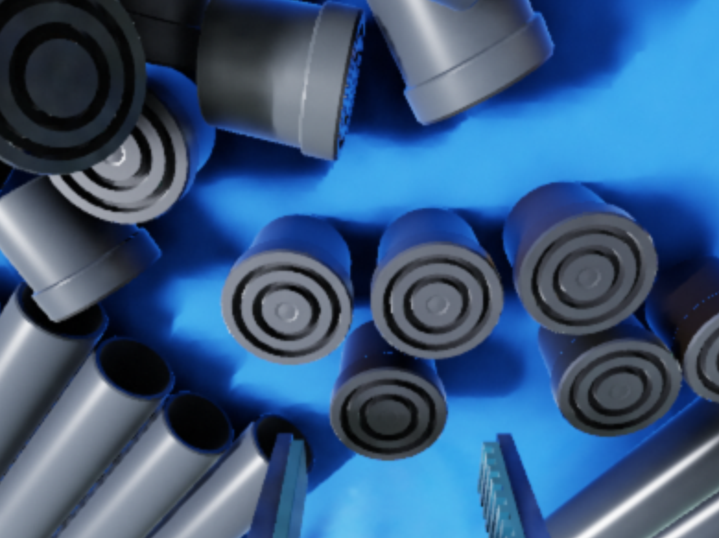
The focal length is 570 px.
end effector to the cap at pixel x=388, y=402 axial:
0.6 inches.
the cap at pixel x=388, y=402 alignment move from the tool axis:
Left by 0.1 inches; up by 0.3 inches.
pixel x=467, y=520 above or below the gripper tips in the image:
Below.
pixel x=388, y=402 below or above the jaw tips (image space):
Above.
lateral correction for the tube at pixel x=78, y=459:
Left.
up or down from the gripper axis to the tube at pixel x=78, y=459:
Down.
